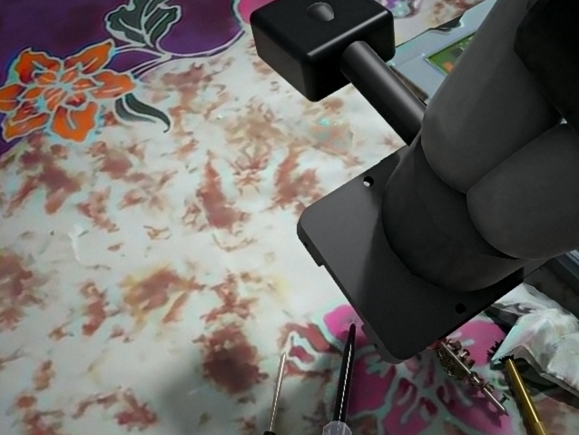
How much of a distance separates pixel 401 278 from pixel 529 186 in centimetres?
7.4

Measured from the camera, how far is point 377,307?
0.902 feet

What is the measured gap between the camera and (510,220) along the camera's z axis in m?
0.22

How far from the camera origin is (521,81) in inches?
8.45

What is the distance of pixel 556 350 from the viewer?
354 mm

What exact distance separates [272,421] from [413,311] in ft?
0.39

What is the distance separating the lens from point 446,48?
500 mm

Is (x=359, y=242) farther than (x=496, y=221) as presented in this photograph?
Yes

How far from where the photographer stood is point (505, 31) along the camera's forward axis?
0.702 ft

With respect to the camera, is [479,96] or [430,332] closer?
[479,96]

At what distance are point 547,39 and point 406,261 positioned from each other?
104 mm

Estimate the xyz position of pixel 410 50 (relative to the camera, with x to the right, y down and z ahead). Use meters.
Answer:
(0.078, -0.108, 0.507)

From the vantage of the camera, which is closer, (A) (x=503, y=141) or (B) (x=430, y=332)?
(A) (x=503, y=141)

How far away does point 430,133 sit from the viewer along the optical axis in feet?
0.77

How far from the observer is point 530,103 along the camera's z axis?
21.7 centimetres

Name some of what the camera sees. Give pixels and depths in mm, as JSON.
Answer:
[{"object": "crumpled white tissue", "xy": [534, 316], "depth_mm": 367}]

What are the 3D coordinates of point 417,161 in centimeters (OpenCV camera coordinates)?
(4.0, -1.8, 24.4)

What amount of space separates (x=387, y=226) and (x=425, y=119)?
2.02 inches
